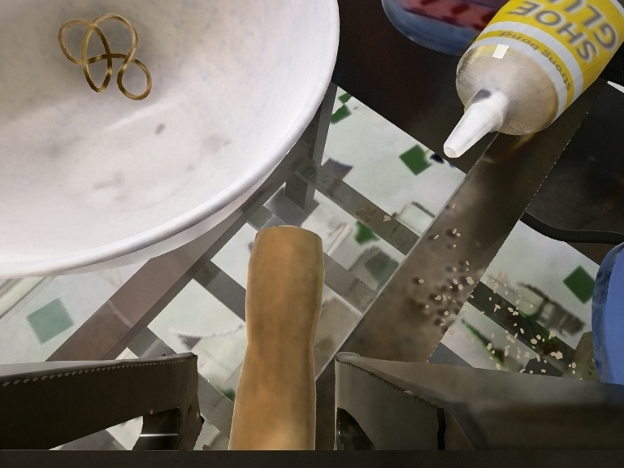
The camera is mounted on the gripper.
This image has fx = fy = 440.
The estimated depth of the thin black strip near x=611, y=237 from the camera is 14.9 cm.
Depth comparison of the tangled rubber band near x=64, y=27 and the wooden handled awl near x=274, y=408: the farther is the tangled rubber band.
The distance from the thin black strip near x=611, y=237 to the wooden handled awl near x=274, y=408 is 12.7 cm.
